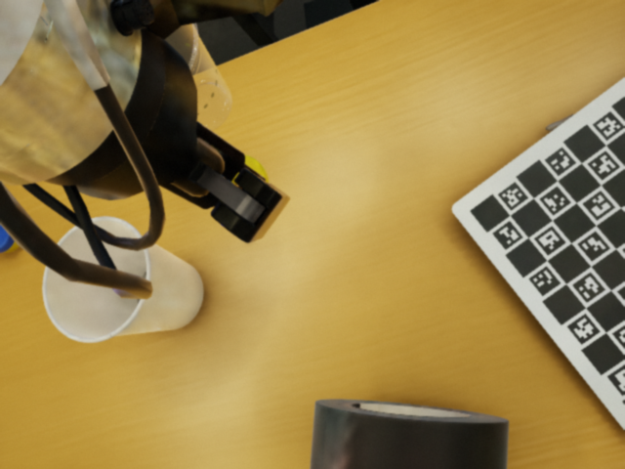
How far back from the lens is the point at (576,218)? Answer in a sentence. The camera is separated from the point at (576,218) by 45 centimetres.
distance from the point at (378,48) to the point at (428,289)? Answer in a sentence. A string stretched from the point at (378,48) to the point at (428,289) would measure 21 centimetres.
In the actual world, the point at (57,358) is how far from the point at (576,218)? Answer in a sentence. Measured point to point, the point at (57,358) and the point at (576,218) are 45 centimetres apart.
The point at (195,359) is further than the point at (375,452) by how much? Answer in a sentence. The distance from the camera to the point at (195,359) minus the distance to the point at (375,452) comes out to 18 centimetres.
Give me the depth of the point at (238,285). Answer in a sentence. The depth at the point at (238,285) is 54 centimetres.
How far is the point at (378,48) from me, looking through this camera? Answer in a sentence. Looking through the camera, the point at (378,48) is about 54 centimetres away.
